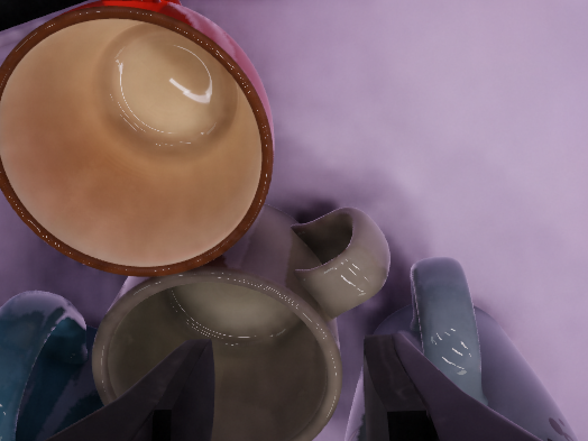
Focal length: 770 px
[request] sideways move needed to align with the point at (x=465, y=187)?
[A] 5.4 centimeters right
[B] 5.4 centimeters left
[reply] [A]
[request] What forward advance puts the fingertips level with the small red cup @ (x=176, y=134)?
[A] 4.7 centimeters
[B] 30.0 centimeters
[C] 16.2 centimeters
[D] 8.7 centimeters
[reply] [D]
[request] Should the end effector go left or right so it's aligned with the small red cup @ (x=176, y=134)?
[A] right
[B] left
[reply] [B]
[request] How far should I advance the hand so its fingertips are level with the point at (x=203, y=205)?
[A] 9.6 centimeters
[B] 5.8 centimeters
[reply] [B]
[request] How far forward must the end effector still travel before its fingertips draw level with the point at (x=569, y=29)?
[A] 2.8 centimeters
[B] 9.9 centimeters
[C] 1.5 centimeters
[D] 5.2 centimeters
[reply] [B]
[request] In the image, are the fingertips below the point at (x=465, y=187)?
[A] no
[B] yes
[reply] [B]
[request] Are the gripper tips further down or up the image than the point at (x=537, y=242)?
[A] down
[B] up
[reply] [A]
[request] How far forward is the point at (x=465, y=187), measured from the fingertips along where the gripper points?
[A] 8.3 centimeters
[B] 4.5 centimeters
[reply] [A]
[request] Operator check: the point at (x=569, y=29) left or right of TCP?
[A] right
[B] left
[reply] [A]
